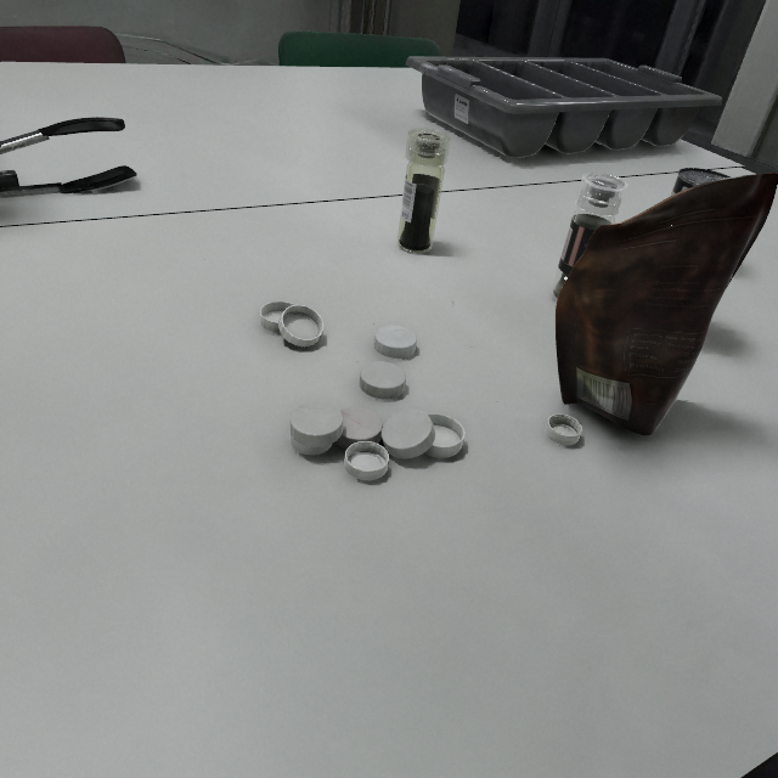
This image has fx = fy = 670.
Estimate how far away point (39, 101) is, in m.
1.093
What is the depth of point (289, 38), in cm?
166.5
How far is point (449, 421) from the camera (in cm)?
53.4
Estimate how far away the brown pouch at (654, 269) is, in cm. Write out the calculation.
True span ≈ 19.4 cm
Opposite edges: (586, 407), (697, 184)
Apparent span = √((697 - 586)² + (407 - 184)²) = 249 px
Depth = focal length × true span / apparent span = 670 × 19.4 / 249 = 52.2 cm
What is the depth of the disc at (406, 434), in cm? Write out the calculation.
True span ≈ 3.9 cm
Opposite edges: (383, 442), (433, 425)
Apparent span = √((433 - 383)² + (442 - 425)²) = 53 px
Depth = focal length × true span / apparent span = 670 × 3.9 / 53 = 49.3 cm
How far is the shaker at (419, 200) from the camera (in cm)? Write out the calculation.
True span ≈ 13.7 cm
Opposite edges: (412, 252), (430, 129)
Apparent span = √((430 - 412)² + (252 - 129)²) = 124 px
Depth = focal length × true span / apparent span = 670 × 13.7 / 124 = 74.0 cm
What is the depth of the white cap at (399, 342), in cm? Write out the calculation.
True span ≈ 3.8 cm
Opposite edges: (374, 338), (415, 345)
Apparent span = √((415 - 374)² + (345 - 338)²) = 42 px
Depth = focal length × true span / apparent span = 670 × 3.8 / 42 = 60.6 cm
